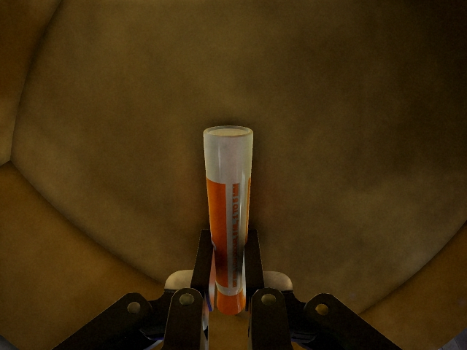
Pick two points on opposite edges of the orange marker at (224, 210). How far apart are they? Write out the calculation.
Real size: about 1.6 cm
Opposite edges: (208, 210), (248, 210)
Size in the image = 248 - 208 = 40 px
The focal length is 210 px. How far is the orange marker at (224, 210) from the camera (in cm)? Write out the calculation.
Depth = focal length * real size / size in the image = 210 * 1.6 / 40 = 8.4 cm
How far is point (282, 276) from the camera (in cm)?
7.7
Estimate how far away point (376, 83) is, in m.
0.073
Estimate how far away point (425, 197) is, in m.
0.102
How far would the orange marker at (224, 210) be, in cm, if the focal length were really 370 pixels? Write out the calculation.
Depth = focal length * real size / size in the image = 370 * 1.6 / 40 = 14.8 cm
